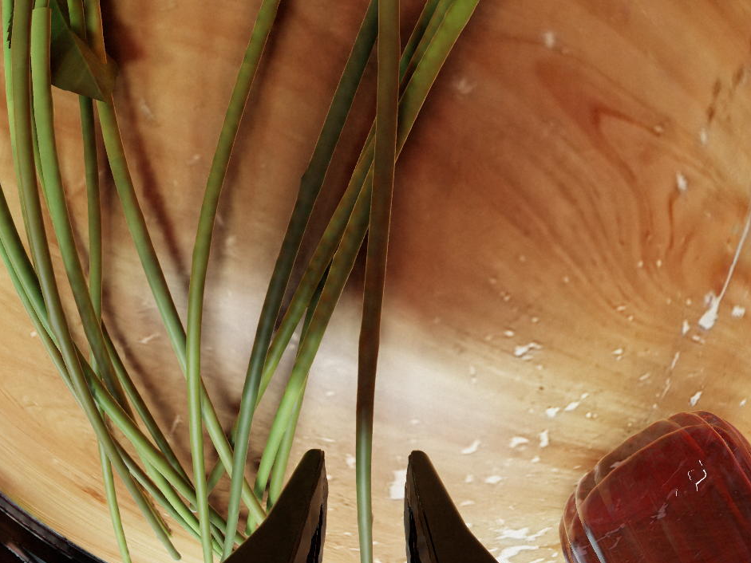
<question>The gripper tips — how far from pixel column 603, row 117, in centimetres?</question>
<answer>11.5 centimetres.</answer>
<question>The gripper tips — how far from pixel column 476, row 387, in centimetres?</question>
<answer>4.8 centimetres.</answer>
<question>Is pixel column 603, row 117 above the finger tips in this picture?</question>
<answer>Yes.</answer>
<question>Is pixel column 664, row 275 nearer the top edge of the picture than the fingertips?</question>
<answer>Yes.</answer>
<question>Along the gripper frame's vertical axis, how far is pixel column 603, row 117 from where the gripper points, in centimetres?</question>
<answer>8.6 centimetres up.</answer>
